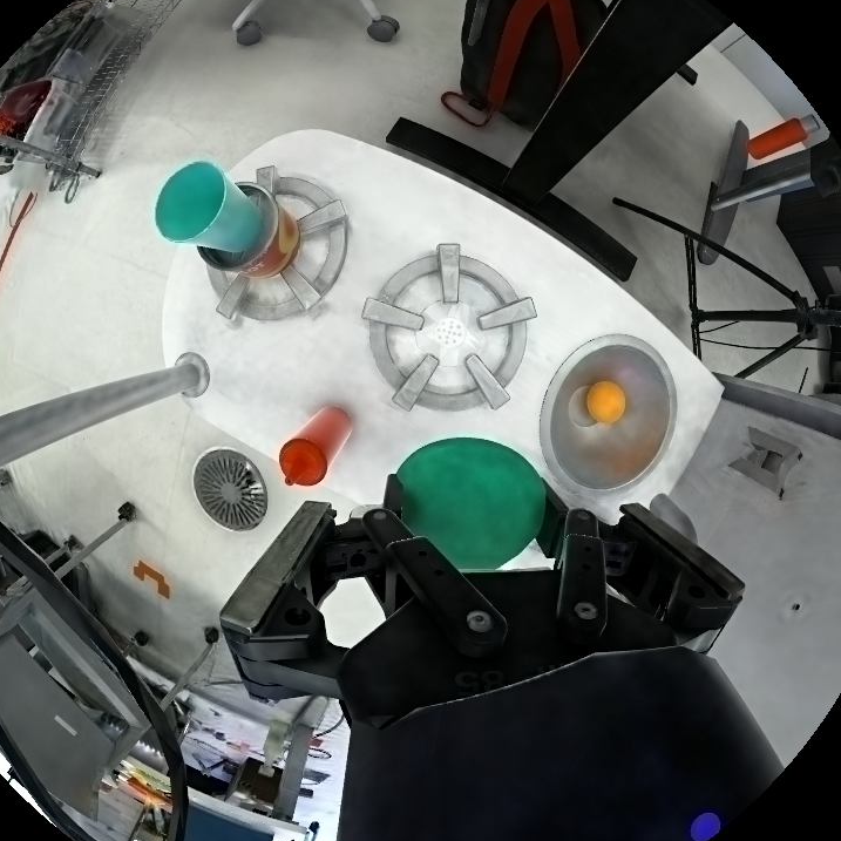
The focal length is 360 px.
### Alignment to the orange ball at (602, 398), two components please: lateral and vertical. (in millimetres) Format: JSON Positive means right and up.
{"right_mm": 171, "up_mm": 14}

### How far would my fingertips travel in a straight line to get to the tin can at (286, 226)? (in millimetres) Format: JSON
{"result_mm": 209}

### Before approaching the teal cup at (229, 211), how far must I move horizontally and vertically to be lined up? (in millimetres) Format: JSON Use signs: + is right and up.
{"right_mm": -123, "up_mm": 143}

### how much further does the gripper need to advance to be level with the red bottle at (309, 463)
(in millimetres) Format: JSON
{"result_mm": 56}

### How far left or right of the fingertips is the red bottle at (309, 463)? (in millimetres) Format: JSON Use signs: + is right.
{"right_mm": -91}

### Give the along-axis distance from the fingertip plane to the grey sink bowl at (602, 458). (in millimetres) Format: JSON
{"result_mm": 189}

### quick check: the grey sink bowl at (602, 458) left or right of the tool tip
Format: JSON
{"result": "right"}

